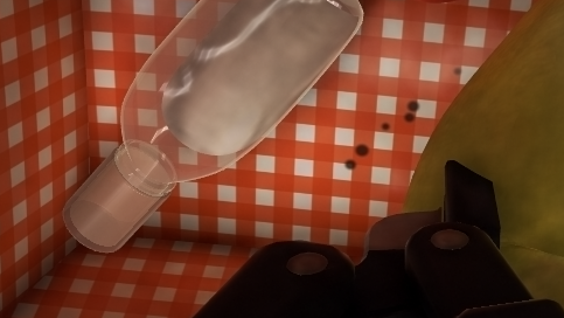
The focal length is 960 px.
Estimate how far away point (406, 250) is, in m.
0.124
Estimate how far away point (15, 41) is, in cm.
22.3
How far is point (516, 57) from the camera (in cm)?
14.8
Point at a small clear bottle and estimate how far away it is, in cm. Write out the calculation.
Pixel: (245, 53)
Opposite edges: (193, 8), (293, 108)
Size in the image = √((293 - 193)² + (108 - 8)²) = 141 px
True size ≈ 3.5 cm
Depth = focal length × true size / size in the image = 960 × 3.5 / 141 = 23.8 cm
